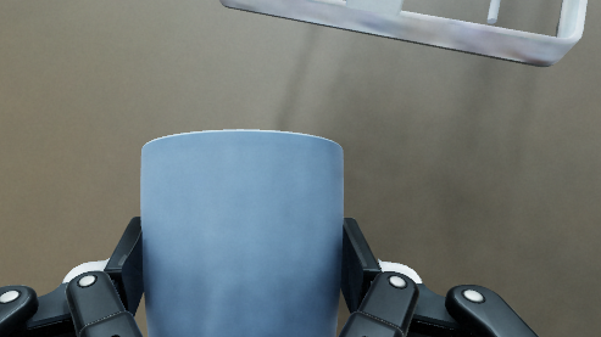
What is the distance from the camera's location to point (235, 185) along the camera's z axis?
116 mm

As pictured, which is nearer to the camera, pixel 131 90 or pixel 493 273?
pixel 493 273

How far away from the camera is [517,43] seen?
14.3 cm

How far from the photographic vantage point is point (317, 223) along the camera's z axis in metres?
0.127

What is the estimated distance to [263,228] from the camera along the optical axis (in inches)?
4.58

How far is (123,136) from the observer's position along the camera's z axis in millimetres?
254

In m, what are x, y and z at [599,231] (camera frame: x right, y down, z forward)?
(0.152, 0.033, 0.228)

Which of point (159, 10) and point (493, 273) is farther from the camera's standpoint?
point (159, 10)

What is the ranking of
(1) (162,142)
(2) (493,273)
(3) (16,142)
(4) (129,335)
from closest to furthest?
1. (4) (129,335)
2. (1) (162,142)
3. (2) (493,273)
4. (3) (16,142)

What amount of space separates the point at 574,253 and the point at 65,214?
0.956ft

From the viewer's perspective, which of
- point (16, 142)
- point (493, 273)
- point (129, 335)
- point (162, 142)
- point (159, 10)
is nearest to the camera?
point (129, 335)

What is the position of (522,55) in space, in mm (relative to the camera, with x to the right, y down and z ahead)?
(75, -39, 148)

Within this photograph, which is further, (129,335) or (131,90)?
(131,90)

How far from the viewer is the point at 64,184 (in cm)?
24.4

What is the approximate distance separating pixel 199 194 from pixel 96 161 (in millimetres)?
170

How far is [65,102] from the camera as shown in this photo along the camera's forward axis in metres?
0.263

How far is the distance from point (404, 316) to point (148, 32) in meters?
0.264

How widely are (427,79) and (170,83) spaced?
0.552 ft

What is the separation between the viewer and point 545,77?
257 mm

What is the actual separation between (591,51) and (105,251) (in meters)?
0.316

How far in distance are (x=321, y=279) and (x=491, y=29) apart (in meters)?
0.100

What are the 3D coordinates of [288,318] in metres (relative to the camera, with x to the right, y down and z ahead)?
(-0.004, 0.044, 0.118)

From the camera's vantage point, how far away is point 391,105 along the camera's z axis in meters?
0.255
